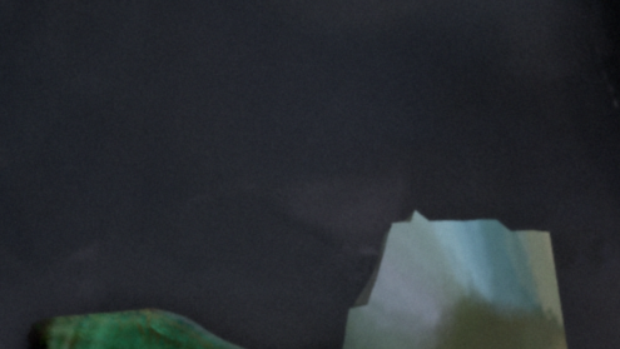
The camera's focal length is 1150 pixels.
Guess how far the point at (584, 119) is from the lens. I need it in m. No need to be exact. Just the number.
0.43
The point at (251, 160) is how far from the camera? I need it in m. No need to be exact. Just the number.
0.38
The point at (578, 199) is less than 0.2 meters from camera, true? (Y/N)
N.
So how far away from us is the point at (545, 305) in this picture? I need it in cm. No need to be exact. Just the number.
29
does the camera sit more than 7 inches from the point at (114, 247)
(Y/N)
Y.
